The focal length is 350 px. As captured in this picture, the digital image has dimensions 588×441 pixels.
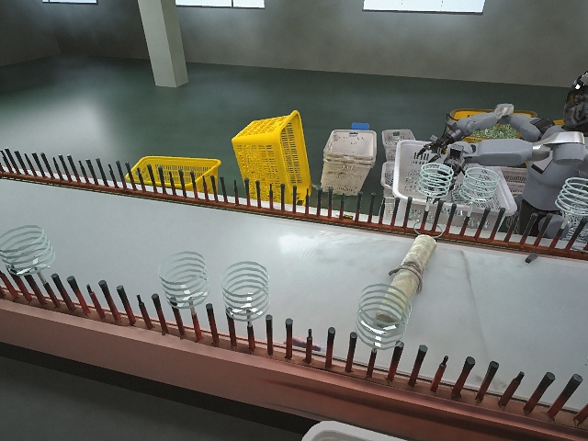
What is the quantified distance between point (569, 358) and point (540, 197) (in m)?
1.011

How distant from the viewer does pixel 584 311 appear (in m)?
1.077

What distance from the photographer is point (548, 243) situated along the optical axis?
4.521 feet

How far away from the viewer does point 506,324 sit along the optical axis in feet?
3.397

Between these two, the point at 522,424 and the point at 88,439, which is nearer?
the point at 522,424

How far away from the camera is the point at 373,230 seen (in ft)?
4.670

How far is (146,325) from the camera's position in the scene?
1.000m

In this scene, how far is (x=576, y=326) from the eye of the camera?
103.1 cm

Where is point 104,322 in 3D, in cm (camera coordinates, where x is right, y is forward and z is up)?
(-56.1, 103.2, -30.0)

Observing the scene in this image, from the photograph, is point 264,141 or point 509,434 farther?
point 264,141

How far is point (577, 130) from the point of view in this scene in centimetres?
154.6

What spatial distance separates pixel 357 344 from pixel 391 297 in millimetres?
174

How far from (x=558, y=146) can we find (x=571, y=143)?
0.124 ft

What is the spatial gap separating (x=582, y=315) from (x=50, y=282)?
1699 mm

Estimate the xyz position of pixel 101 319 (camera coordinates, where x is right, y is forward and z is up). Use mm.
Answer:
(-572, 1037, -293)

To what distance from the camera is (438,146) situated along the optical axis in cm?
195.6

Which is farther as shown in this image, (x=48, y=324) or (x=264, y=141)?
(x=264, y=141)
